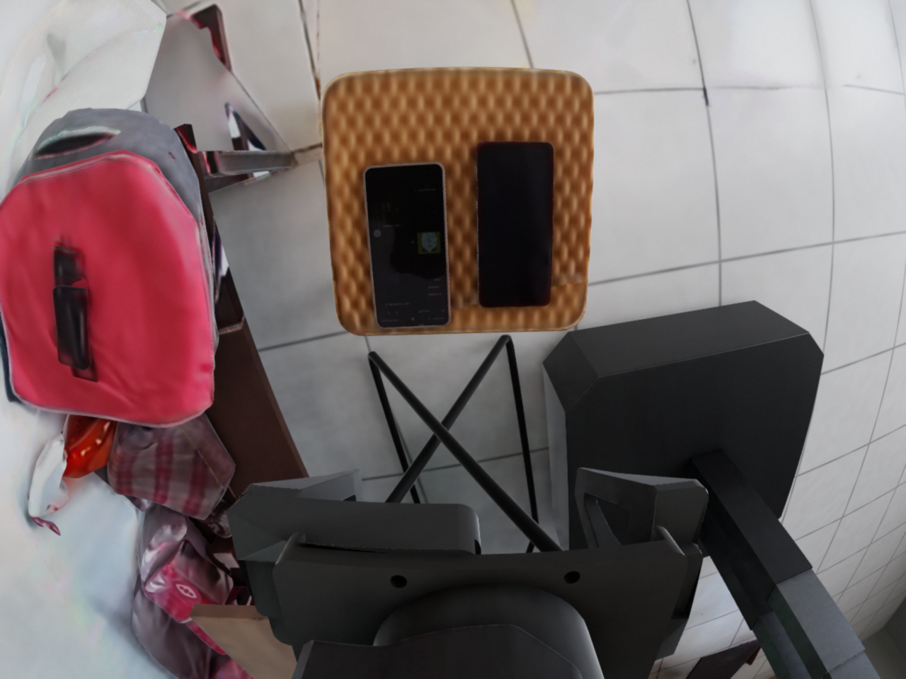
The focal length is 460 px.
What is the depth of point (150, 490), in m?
0.57
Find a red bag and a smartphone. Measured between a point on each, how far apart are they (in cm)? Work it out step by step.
Red bag: at (145, 268), depth ≈ 38.6 cm
Smartphone: at (410, 192), depth ≈ 42.3 cm
Difference across the image ≈ 27.7 cm
Depth difference = 42.3 - 38.6 = 3.7 cm
Straight-line distance = sqrt(difference across the image^2 + depth difference^2) = sqrt(27.7^2 + 3.7^2) = 27.9 cm
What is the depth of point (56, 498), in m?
0.42
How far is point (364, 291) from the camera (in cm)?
47.0
